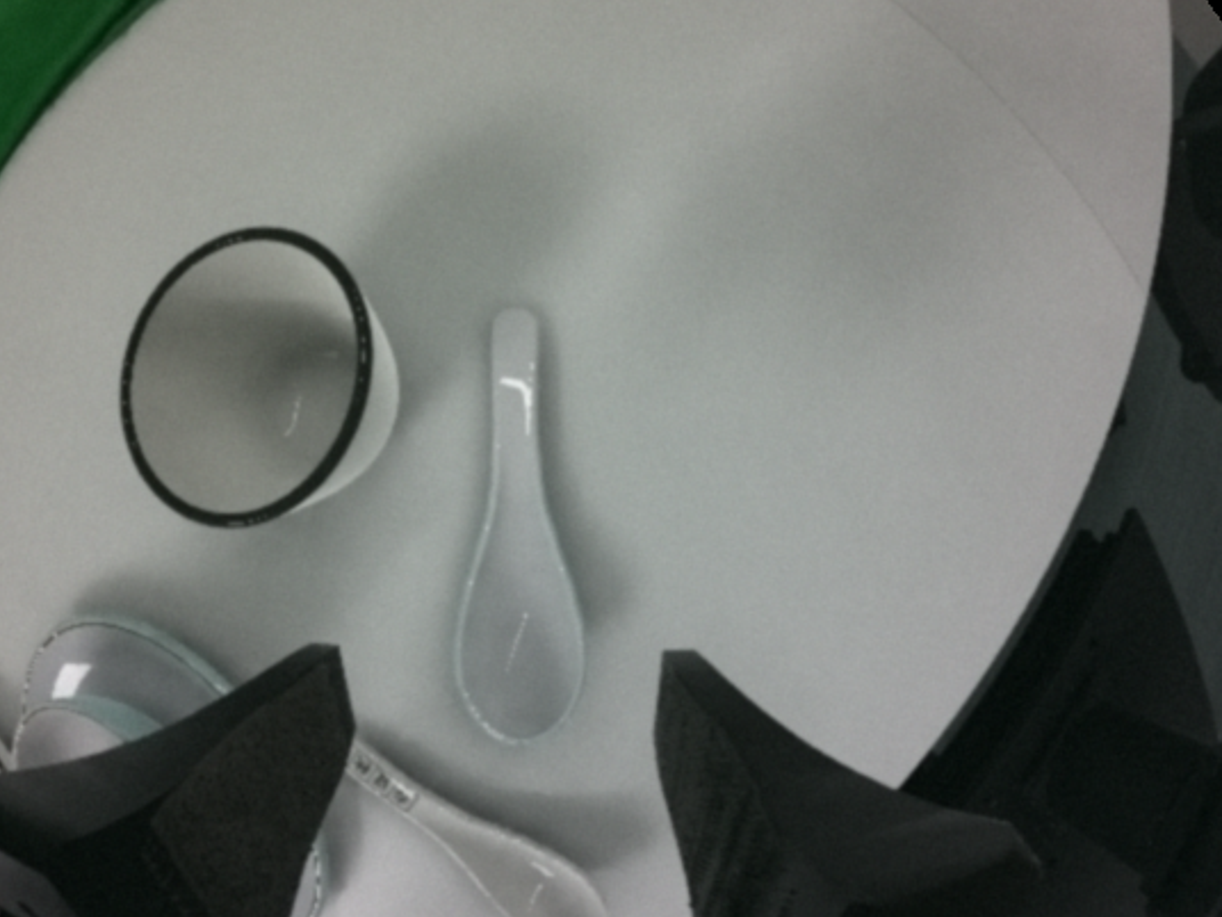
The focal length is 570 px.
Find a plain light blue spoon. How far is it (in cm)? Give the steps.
Position in the image: (507, 635)
Edge pixels: (520, 308), (520, 743)
Apparent size = 743 − 308 = 435 px
Actual size ≈ 14.4 cm
Distance from the camera = focal length × actual size ÷ apparent size = 570 × 14.4 ÷ 435 = 18.9 cm
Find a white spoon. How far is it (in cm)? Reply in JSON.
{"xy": [564, 888], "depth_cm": 18.9}
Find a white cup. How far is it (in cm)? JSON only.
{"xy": [210, 400], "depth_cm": 15.6}
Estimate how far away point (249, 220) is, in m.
0.192
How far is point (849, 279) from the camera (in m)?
0.192
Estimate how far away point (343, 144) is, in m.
0.191
